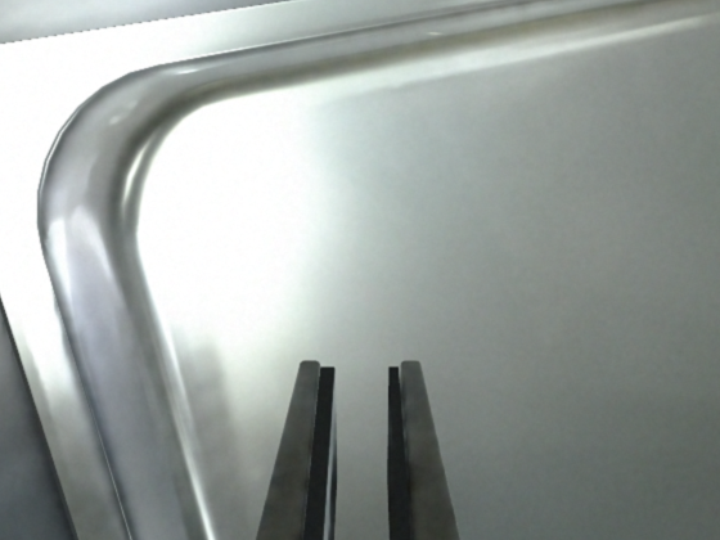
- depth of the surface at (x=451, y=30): 28.4 centimetres
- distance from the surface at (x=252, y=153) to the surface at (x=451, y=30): 9.5 centimetres
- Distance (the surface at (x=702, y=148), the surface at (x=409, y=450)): 23.5 centimetres
